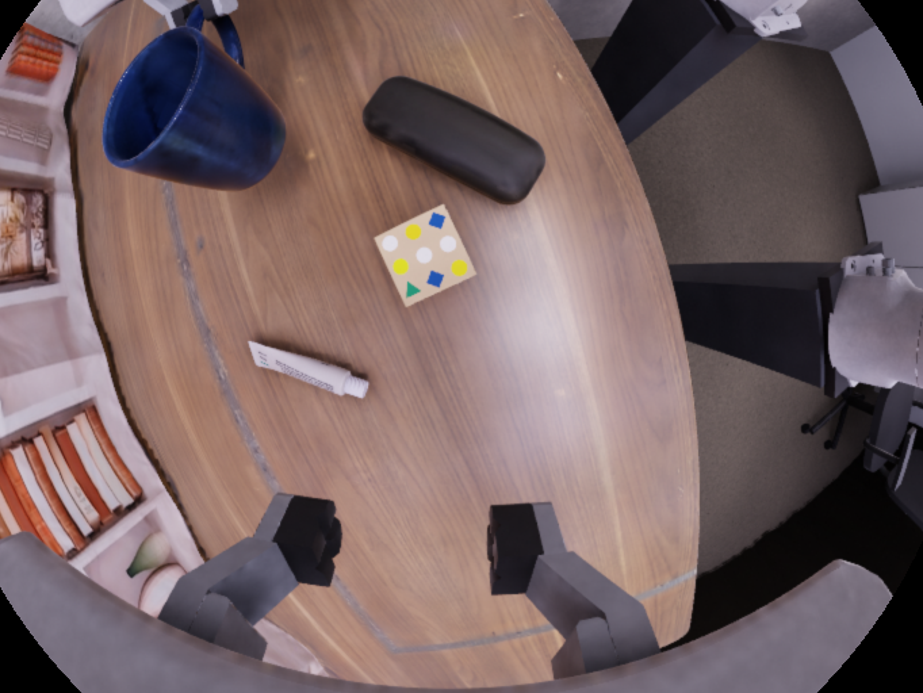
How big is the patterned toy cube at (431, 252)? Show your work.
Physical span ≈ 5.5 cm
Opposite edges: (389, 272), (460, 239)
Span in the image = sqrt((460 - 389)^2 + (272 - 239)^2) = 78 px
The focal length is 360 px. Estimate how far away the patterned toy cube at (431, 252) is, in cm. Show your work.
Depth = focal length * physical span / span in the image = 360 * 5.5 / 78 = 25.4 cm
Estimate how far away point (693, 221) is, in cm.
108.9
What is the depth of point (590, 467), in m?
0.324
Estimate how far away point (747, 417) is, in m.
1.169
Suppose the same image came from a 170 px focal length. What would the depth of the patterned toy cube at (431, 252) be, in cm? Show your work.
Depth = focal length * physical span / span in the image = 170 * 5.5 / 78 = 12.0 cm
